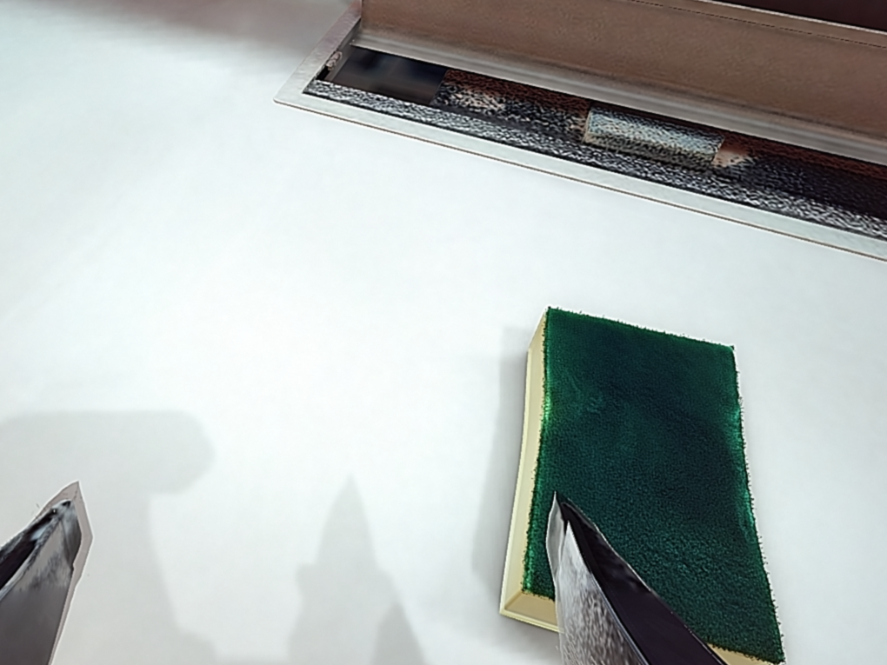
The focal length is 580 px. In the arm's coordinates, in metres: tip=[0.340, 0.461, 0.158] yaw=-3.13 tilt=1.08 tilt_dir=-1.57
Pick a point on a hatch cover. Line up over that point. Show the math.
Hatch cover: at (768, 61)
Spot straight below the gripper: (329, 619)
Error right in the picture: about 0.244 m
Error up in the picture: about 0.277 m
Picture right, in the arm's axes = (cos(yaw), sin(yaw)) = (cos(-3.13), sin(-3.13)) = (-1.000, -0.012)
Picture up, in the arm's axes = (-sin(yaw), cos(yaw)) = (0.012, -1.000)
Move = error right * picture right + error up * picture up = 0.244 * (-1.000, -0.012) + 0.277 * (0.012, -1.000) = (-0.241, -0.280) m
New position = tip + move = (0.340, 0.461) + (-0.241, -0.280) = (0.099, 0.181) m
Length of the move = sqrt((-0.241)^2 + (-0.280)^2) = 0.369 m
Lined up to begin with (within 0.02 m)? 0.369 >= 0.02, so no
